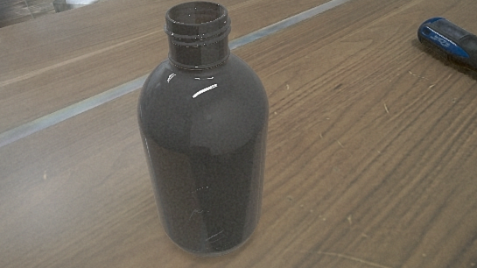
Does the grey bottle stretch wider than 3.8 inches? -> no
